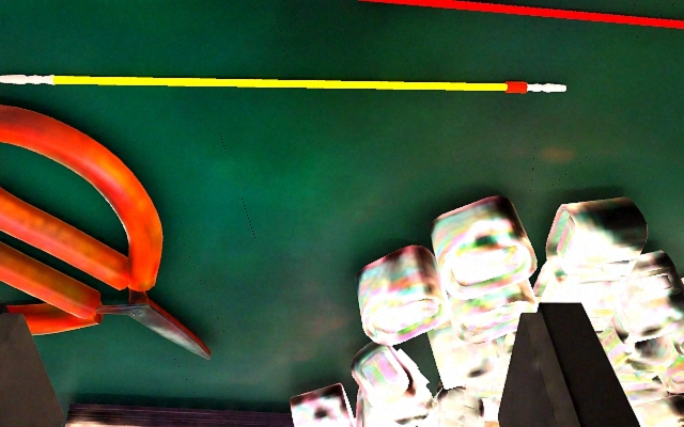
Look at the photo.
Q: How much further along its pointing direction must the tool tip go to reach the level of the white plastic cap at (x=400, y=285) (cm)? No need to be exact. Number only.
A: 9
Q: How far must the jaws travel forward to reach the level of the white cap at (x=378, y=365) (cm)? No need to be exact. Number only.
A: 10
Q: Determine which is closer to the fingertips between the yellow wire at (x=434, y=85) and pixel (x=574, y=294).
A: yellow wire at (x=434, y=85)
